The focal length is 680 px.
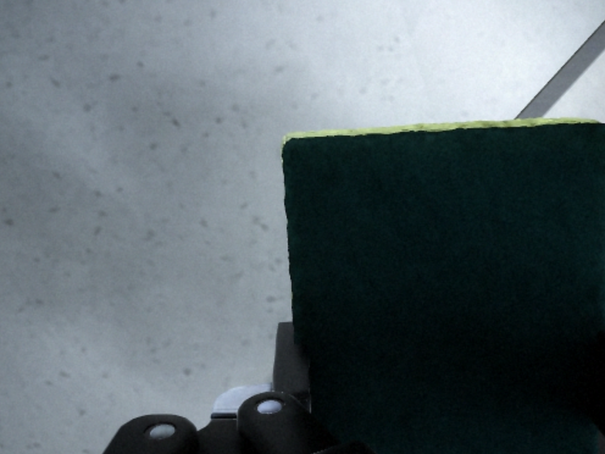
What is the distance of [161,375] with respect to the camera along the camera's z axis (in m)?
0.264

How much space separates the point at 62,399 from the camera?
0.855 ft

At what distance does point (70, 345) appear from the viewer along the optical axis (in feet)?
0.832

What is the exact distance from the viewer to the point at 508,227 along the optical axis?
0.142 m

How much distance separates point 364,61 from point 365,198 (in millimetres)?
109

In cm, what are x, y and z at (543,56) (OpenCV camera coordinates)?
(8.8, -6.2, 24.7)

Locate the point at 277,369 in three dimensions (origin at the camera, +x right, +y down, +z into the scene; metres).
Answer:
(-0.005, 0.029, 0.139)

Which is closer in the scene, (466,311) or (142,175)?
(466,311)

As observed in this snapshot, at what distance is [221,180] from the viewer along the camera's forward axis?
9.54 inches

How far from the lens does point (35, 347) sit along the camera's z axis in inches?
9.91

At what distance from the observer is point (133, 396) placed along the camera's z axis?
0.870 ft

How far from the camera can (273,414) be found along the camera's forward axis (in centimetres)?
11.7

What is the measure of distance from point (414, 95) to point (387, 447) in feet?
0.439

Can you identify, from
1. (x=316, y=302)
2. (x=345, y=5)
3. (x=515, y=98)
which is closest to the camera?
(x=316, y=302)

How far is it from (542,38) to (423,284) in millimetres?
142

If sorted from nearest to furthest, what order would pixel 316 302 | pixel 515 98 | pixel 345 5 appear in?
pixel 316 302
pixel 345 5
pixel 515 98

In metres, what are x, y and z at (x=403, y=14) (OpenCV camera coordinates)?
(0.035, -0.074, 0.234)

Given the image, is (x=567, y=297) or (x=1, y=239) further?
(x=1, y=239)

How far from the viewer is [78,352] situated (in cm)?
25.5

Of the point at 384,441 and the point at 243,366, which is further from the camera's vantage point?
the point at 243,366

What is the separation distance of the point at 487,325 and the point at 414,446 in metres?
0.033

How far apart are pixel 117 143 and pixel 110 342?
0.252ft

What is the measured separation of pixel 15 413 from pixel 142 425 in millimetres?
170
